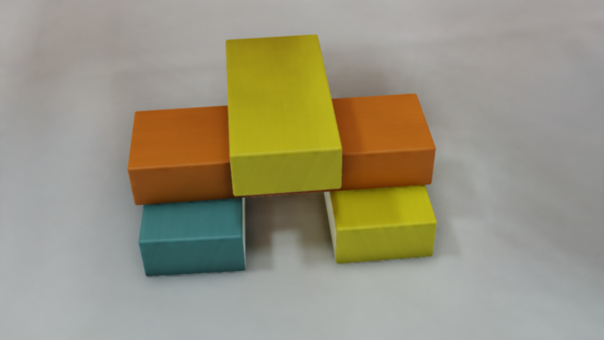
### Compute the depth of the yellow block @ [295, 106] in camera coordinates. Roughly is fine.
21 cm

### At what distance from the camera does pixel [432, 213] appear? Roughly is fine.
22 cm

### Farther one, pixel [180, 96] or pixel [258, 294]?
Pixel [180, 96]

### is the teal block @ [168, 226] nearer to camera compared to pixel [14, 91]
Yes

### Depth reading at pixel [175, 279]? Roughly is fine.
22 cm

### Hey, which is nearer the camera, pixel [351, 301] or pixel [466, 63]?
Pixel [351, 301]

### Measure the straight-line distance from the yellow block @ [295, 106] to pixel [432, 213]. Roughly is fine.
5 cm

